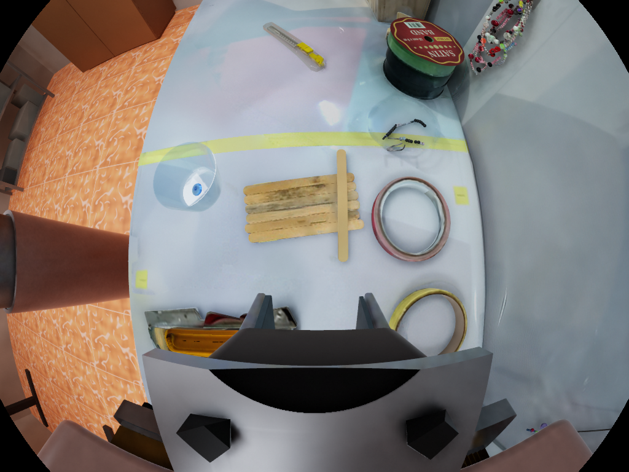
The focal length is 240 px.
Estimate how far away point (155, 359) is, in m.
0.01
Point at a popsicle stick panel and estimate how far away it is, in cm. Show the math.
Position in the image: (315, 209)
Endpoints: (248, 214), (337, 203)
Size in the image = √((337 - 248)² + (214 - 203)²) = 90 px
Actual size ≈ 8.9 cm
Distance = focal length · actual size / size in the image = 240 · 8.9 / 90 = 23.7 cm
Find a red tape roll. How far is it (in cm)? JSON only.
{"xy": [424, 255], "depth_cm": 21.9}
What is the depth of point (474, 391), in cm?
1.3
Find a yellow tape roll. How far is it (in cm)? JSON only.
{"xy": [394, 324], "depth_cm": 21.0}
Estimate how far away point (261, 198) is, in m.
0.23
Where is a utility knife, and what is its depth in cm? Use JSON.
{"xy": [314, 65], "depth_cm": 24.8}
